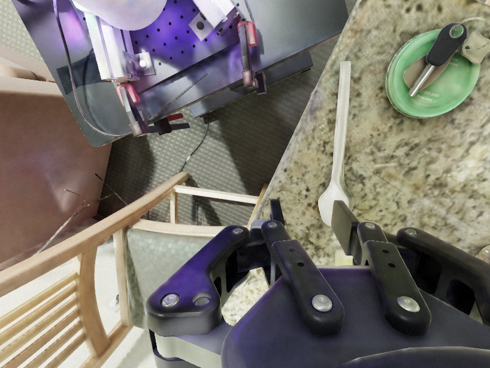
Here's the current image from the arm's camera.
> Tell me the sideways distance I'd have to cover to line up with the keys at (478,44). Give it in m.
right: 0.143 metres
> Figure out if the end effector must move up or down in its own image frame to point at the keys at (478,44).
up
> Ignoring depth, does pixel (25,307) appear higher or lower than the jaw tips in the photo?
lower
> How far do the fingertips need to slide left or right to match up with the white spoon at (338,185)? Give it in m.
right: 0.049 metres
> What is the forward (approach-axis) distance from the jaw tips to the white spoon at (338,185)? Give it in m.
0.076 metres
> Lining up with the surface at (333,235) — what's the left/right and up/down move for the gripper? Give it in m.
right: 0.050 metres, then down: 0.069 metres
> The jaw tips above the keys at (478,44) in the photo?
no
